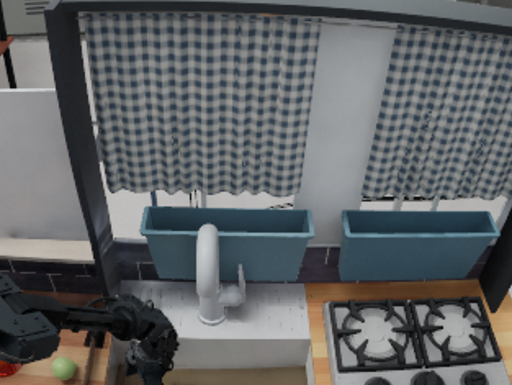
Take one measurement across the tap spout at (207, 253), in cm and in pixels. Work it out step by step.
Physical size ≈ 9.7 cm
Edges: (207, 224), (207, 298)
Apparent size = 298 - 224 = 74 px
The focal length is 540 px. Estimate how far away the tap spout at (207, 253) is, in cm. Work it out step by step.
Distance from the camera = focal length * physical size / apparent size = 540 * 9.7 / 74 = 70.8 cm
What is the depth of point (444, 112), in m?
0.71
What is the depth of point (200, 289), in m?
0.68
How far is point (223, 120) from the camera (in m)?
0.69
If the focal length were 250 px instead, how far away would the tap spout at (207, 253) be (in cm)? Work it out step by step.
Distance from the camera = focal length * physical size / apparent size = 250 * 9.7 / 74 = 32.8 cm
